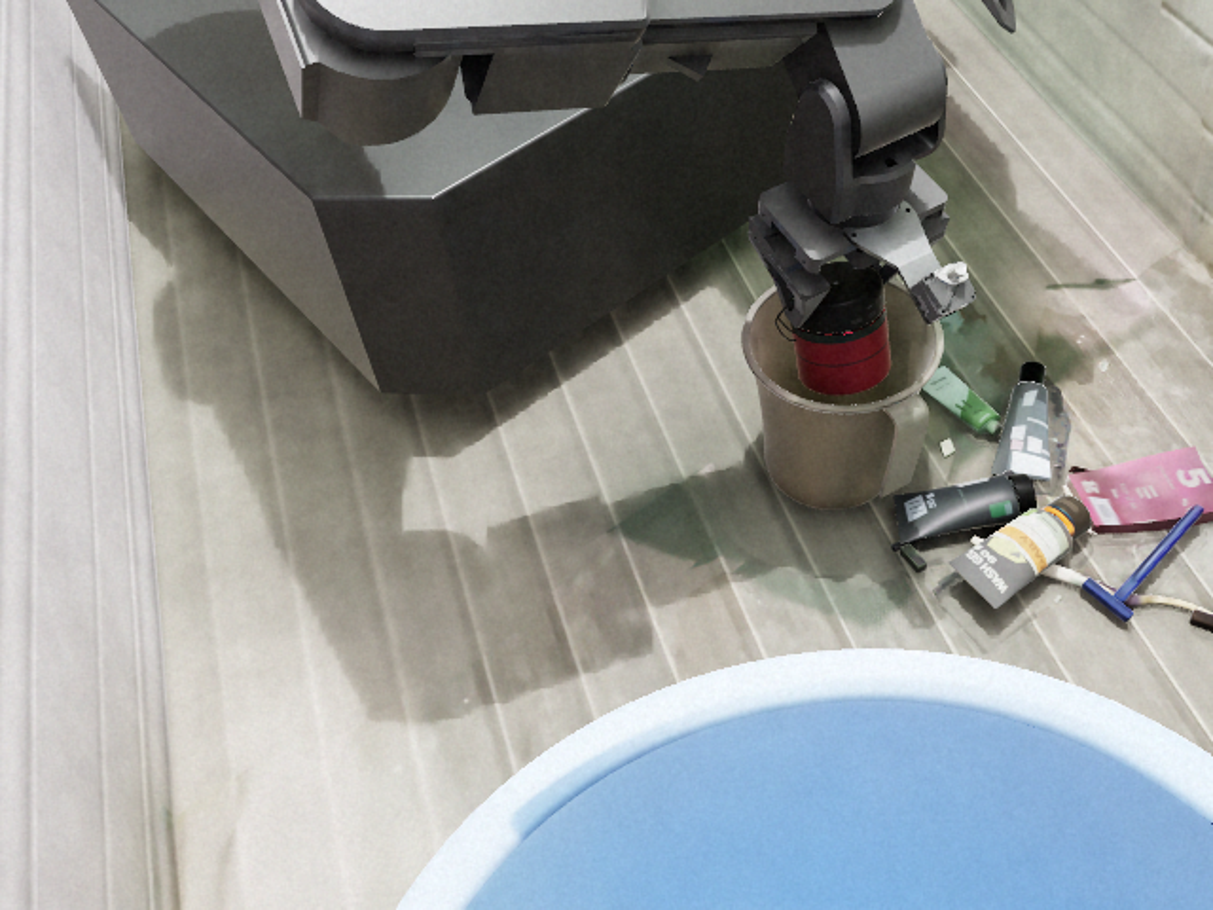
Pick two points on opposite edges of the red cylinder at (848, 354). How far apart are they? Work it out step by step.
Physical span: about 6.5 cm
Opposite edges: (796, 362), (889, 348)
Apparent span = sqrt((889 - 796)^2 + (362 - 348)^2) = 94 px
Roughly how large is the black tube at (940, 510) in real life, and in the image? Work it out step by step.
Physical span: about 9.1 cm
Opposite edges: (896, 519), (1017, 496)
Apparent span = sqrt((1017 - 896)^2 + (519 - 496)^2) = 123 px
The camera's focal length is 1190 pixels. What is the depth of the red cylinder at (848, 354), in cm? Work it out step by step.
Distance from the camera = focal length * physical span / apparent span = 1190 * 6.5 / 94 = 82.3 cm
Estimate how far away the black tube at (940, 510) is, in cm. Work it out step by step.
Distance from the camera = focal length * physical span / apparent span = 1190 * 9.1 / 123 = 88.0 cm
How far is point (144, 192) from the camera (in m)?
1.27
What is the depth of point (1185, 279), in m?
1.06
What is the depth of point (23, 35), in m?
1.05
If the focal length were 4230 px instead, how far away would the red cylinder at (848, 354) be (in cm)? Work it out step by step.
Distance from the camera = focal length * physical span / apparent span = 4230 * 6.5 / 94 = 292.5 cm
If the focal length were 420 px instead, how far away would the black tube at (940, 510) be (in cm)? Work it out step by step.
Distance from the camera = focal length * physical span / apparent span = 420 * 9.1 / 123 = 31.1 cm
